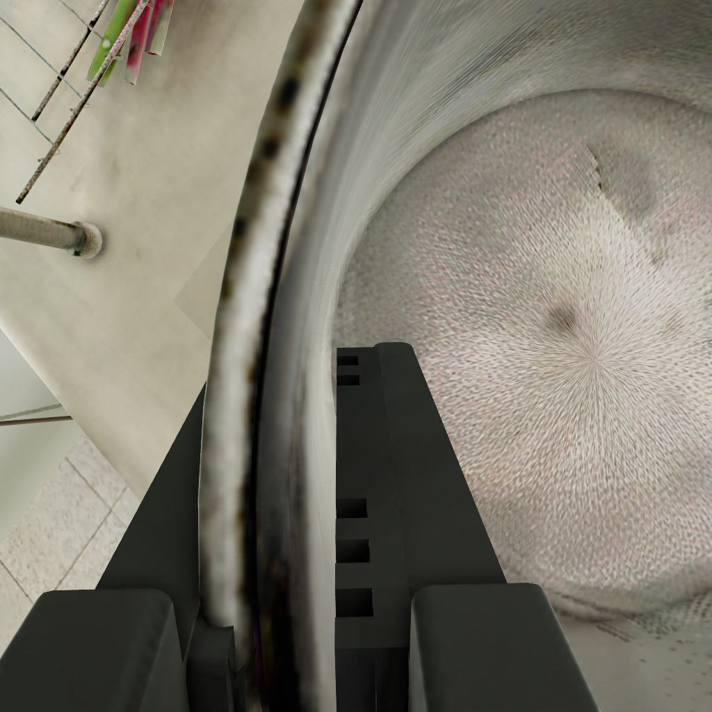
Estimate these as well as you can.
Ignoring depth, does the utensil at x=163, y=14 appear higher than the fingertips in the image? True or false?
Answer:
true
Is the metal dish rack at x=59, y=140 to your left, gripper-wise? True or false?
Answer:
true
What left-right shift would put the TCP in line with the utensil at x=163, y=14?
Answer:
left by 8.9 centimeters
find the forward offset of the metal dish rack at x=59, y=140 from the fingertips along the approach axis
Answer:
approximately 31.2 centimeters
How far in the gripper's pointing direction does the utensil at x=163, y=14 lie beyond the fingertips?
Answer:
approximately 33.6 centimeters
